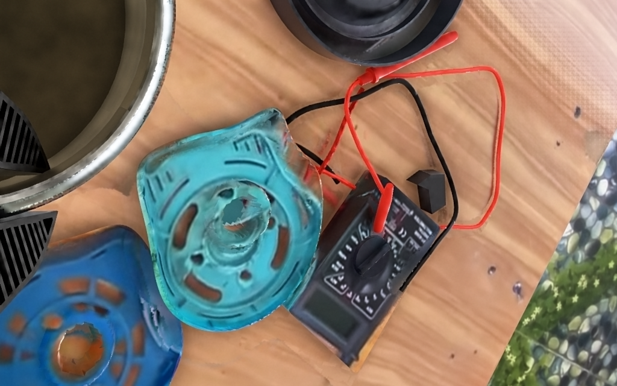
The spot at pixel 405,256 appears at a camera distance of 18.9 in.
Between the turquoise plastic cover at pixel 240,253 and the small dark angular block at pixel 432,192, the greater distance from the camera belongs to the small dark angular block.
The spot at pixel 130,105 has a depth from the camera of 6.4 in.
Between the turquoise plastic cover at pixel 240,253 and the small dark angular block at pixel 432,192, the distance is 6.3 in.
